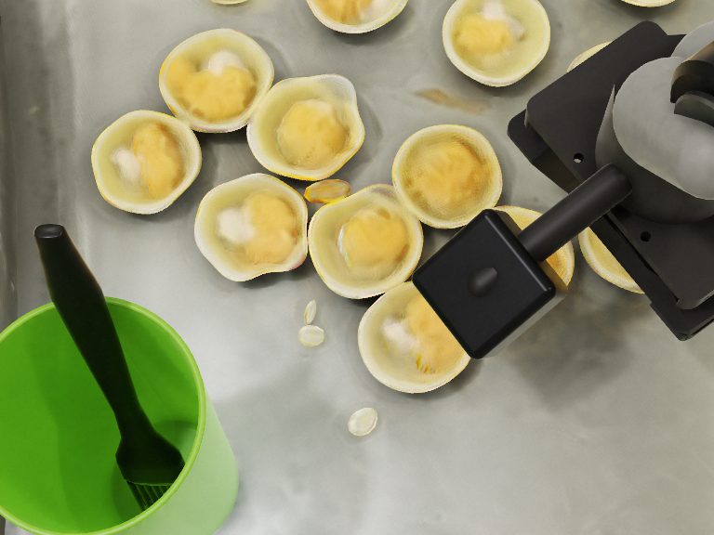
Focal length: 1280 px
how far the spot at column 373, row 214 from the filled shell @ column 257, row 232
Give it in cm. 5.5 centimeters
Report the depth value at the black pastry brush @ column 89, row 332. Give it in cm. 43.1 centimeters
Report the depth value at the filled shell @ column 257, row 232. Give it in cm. 59.8 centimeters
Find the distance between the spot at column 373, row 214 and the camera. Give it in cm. 59.7 centimeters
